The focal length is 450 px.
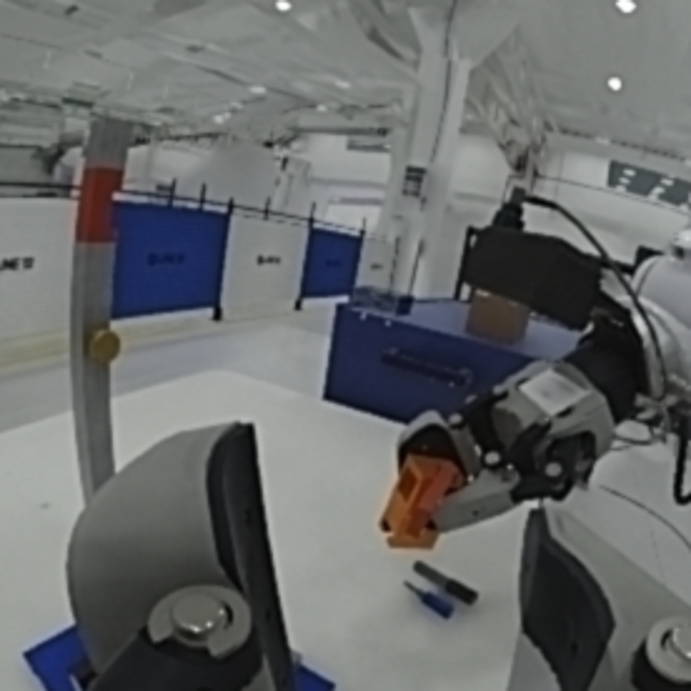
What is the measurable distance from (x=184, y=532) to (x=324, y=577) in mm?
330

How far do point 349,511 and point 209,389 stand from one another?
0.378 metres

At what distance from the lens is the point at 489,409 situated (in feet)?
0.842

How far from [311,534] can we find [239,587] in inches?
14.62

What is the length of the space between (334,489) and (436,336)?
316 millimetres

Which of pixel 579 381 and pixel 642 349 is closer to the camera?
pixel 642 349

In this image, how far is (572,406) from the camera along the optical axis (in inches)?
8.75

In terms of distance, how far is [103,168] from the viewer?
0.152 m

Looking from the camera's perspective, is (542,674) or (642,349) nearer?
(642,349)

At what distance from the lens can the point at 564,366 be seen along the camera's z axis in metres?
0.246

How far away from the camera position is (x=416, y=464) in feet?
0.780

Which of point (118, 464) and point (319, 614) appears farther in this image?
point (118, 464)

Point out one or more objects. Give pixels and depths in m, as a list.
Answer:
- orange block (401, 514): 0.236 m
- column (93, 421): 0.174 m

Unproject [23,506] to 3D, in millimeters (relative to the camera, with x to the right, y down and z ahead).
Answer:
(-306, 139, 327)

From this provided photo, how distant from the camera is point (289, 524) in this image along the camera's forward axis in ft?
1.281

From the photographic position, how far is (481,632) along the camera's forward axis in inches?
10.81

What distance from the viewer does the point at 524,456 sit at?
21.4cm

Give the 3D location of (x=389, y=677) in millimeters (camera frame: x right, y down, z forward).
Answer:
(24, 211, 230)
